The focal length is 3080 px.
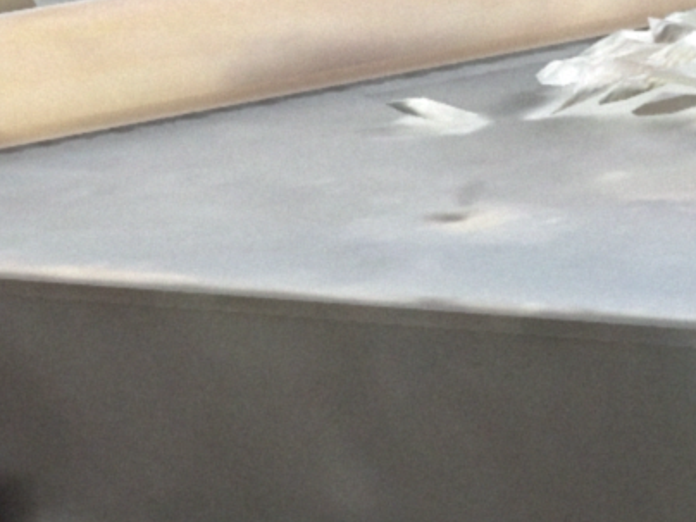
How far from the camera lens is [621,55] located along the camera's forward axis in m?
0.256

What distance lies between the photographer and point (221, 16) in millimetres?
264

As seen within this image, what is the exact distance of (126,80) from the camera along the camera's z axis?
0.855 feet

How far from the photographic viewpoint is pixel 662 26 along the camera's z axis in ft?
0.861

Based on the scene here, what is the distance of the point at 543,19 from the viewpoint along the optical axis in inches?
10.86

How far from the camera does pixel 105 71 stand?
10.22 inches

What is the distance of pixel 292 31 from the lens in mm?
266

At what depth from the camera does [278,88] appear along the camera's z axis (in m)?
0.269
